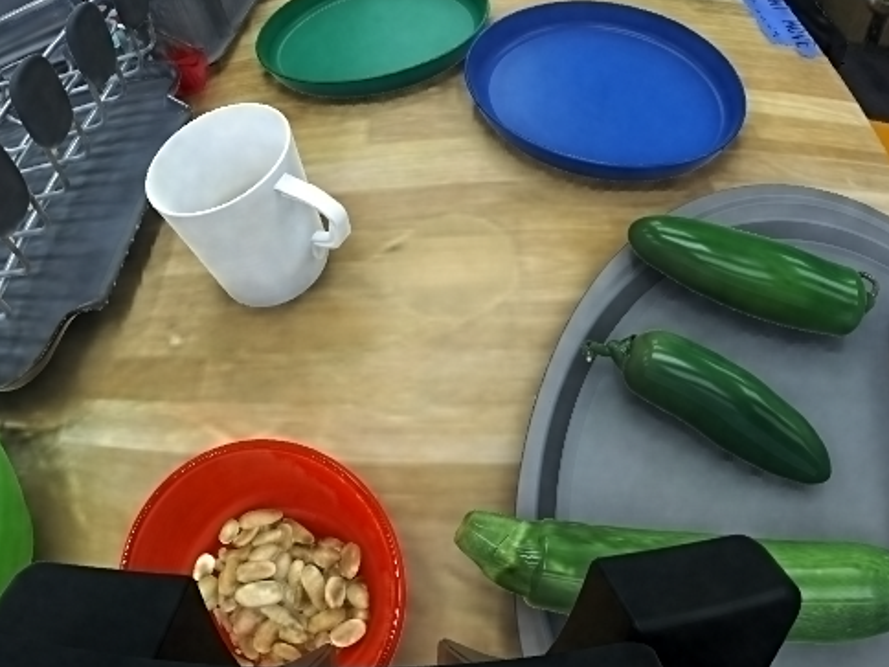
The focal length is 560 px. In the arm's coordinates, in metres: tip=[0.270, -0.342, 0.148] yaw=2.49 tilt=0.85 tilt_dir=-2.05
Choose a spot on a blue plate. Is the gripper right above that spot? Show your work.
Blue plate: at (619, 83)
Where the gripper would land: (419, 643)
Error right in the picture: about 0.156 m
Error up in the picture: about 0.313 m
Picture right, in the arm's axes = (cos(yaw), sin(yaw)) = (cos(2.49), sin(2.49)) = (-0.795, 0.606)
Picture up, in the arm's axes = (-sin(yaw), cos(yaw)) = (-0.606, -0.795)
Move = error right * picture right + error up * picture up = 0.156 * (-0.795, 0.606) + 0.313 * (-0.606, -0.795) = (-0.314, -0.154) m
New position = tip + move = (0.270, -0.342) + (-0.314, -0.154) = (-0.044, -0.496) m
Distance to move = sqrt((-0.314)^2 + (-0.154)^2) = 0.350 m
Lined up (within 0.02 m)? 0.350 >= 0.02, so no
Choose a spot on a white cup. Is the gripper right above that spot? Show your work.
White cup: at (199, 180)
Where the gripper would land: (419, 643)
Error right in the picture: about -0.097 m
Error up in the picture: about 0.220 m
Picture right, in the arm's axes = (cos(yaw), sin(yaw)) = (cos(2.49), sin(2.49)) = (-0.795, 0.606)
Picture up, in the arm's axes = (-sin(yaw), cos(yaw)) = (-0.606, -0.795)
Move = error right * picture right + error up * picture up = -0.097 * (-0.795, 0.606) + 0.220 * (-0.606, -0.795) = (-0.056, -0.234) m
New position = tip + move = (0.270, -0.342) + (-0.056, -0.234) = (0.214, -0.576) m
Distance to move = sqrt((-0.056)^2 + (-0.234)^2) = 0.241 m
Lined up (within 0.02 m)? 0.241 >= 0.02, so no
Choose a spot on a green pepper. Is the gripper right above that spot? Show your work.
Green pepper: at (792, 296)
Where the gripper would land: (419, 643)
Error right in the picture: about 0.181 m
Error up in the picture: about 0.119 m
Picture right, in the arm's axes = (cos(yaw), sin(yaw)) = (cos(2.49), sin(2.49)) = (-0.795, 0.606)
Picture up, in the arm's axes = (-sin(yaw), cos(yaw)) = (-0.606, -0.795)
Move = error right * picture right + error up * picture up = 0.181 * (-0.795, 0.606) + 0.119 * (-0.606, -0.795) = (-0.216, 0.015) m
New position = tip + move = (0.270, -0.342) + (-0.216, 0.015) = (0.054, -0.327) m
Distance to move = sqrt((-0.216)^2 + 0.015^2) = 0.217 m
Lined up (within 0.02 m)? 0.217 >= 0.02, so no
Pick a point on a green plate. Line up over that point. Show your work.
Green plate: at (384, 52)
Where the gripper would land: (419, 643)
Error right in the picture: about 0.000 m
Error up in the picture: about 0.385 m
Picture right, in the arm's axes = (cos(yaw), sin(yaw)) = (cos(2.49), sin(2.49)) = (-0.795, 0.606)
Picture up, in the arm's axes = (-sin(yaw), cos(yaw)) = (-0.606, -0.795)
Move = error right * picture right + error up * picture up = 0.000 * (-0.795, 0.606) + 0.385 * (-0.606, -0.795) = (-0.233, -0.306) m
New position = tip + move = (0.270, -0.342) + (-0.233, -0.306) = (0.037, -0.648) m
Distance to move = sqrt((-0.233)^2 + (-0.306)^2) = 0.385 m
Already lined up (within 0.02 m)? 0.385 >= 0.02, so no
